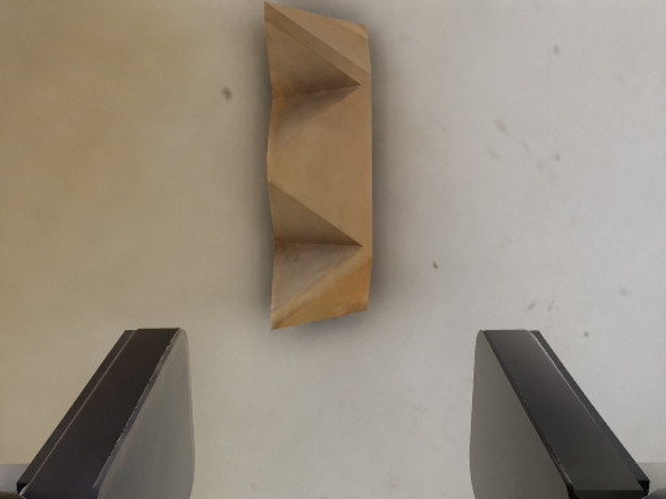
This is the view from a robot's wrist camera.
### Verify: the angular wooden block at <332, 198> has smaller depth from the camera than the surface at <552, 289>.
Yes

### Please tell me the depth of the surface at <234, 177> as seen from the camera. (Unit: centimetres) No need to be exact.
17 centimetres

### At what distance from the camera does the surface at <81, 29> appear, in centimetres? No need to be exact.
17 centimetres

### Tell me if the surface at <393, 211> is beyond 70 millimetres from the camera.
Yes

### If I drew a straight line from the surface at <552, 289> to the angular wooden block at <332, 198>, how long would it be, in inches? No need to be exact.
2 inches

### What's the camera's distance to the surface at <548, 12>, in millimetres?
165 millimetres

